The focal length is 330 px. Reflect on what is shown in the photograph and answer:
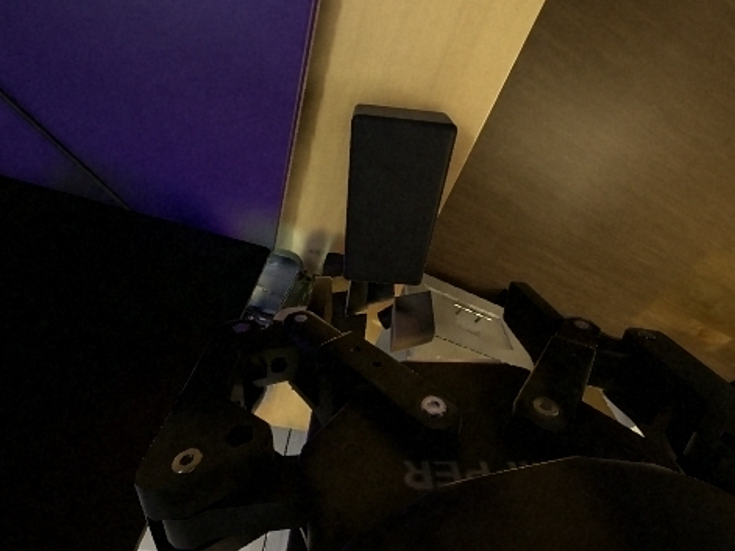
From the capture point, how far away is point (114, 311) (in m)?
0.21

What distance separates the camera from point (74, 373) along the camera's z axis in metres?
0.18

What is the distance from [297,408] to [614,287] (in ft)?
4.39

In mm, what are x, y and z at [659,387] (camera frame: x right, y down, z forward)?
(97, 37, 108)

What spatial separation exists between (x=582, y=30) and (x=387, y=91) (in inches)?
35.08

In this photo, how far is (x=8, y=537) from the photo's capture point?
129 millimetres

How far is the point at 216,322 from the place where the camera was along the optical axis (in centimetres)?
23.3

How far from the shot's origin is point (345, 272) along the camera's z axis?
301 millimetres

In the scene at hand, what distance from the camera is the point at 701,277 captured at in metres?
1.24

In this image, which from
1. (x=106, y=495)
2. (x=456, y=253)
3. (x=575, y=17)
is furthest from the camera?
(x=456, y=253)

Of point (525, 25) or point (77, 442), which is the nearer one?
point (77, 442)

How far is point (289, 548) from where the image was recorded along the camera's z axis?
18.0cm

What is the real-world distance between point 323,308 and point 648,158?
4.192ft

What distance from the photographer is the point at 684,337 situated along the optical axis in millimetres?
1440

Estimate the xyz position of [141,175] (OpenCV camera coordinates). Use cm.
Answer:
(-18.9, -8.4, 27.6)

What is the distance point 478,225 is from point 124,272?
1.08 m

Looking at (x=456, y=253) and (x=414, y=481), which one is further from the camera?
(x=456, y=253)
